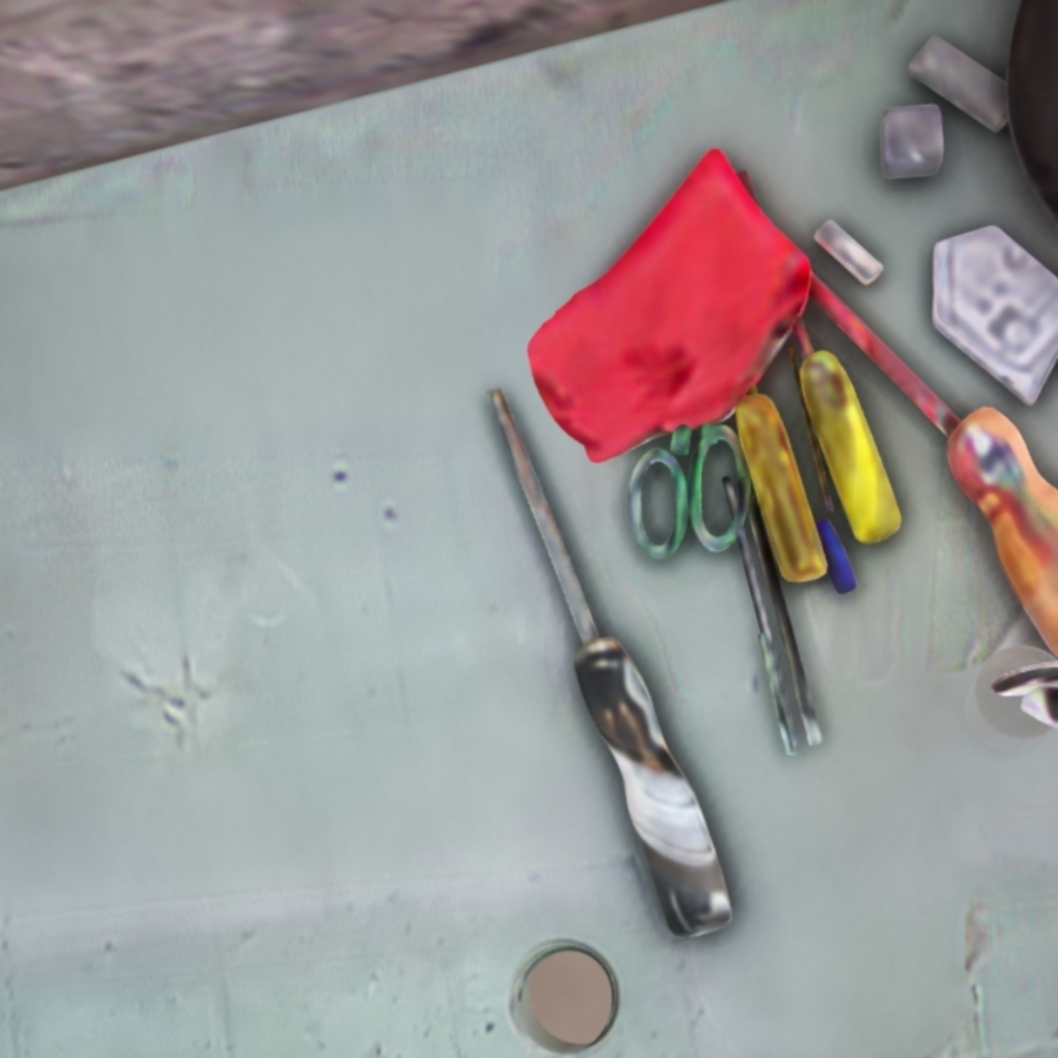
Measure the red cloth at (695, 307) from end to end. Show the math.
Real span ≈ 12.3 cm
Endpoints: (571, 437), (774, 226)
Span in pixels = √((774 - 571)² + (437 - 226)²) = 293 px
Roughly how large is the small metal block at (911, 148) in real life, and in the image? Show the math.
Real span ≈ 2.9 cm
Endpoints: (909, 106), (913, 176)
Span in pixels = √((913 - 909)² + (176 - 106)²) = 70 px
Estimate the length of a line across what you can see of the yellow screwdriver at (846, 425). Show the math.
Real span ≈ 2.0 cm
Endpoints: (817, 436), (864, 419)
Span in pixels = √((864 - 817)² + (436 - 419)²) = 50 px
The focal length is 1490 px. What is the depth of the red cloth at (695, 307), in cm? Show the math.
Distance = focal length × real span / span in pixels = 1490 × 12.3 / 293 = 62.5 cm
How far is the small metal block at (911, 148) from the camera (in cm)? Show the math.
Distance = focal length × real span / span in pixels = 1490 × 2.9 / 70 = 61.7 cm
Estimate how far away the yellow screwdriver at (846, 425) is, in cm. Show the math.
Distance = focal length × real span / span in pixels = 1490 × 2.0 / 50 = 59.6 cm
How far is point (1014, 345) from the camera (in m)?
0.605
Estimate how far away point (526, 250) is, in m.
0.667
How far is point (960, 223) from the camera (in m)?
0.629
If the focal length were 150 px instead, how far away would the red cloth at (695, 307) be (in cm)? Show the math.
Distance = focal length × real span / span in pixels = 150 × 12.3 / 293 = 6.3 cm
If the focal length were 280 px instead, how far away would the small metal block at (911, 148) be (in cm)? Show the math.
Distance = focal length × real span / span in pixels = 280 × 2.9 / 70 = 11.6 cm
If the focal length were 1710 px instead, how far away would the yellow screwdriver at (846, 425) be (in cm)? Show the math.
Distance = focal length × real span / span in pixels = 1710 × 2.0 / 50 = 68.4 cm
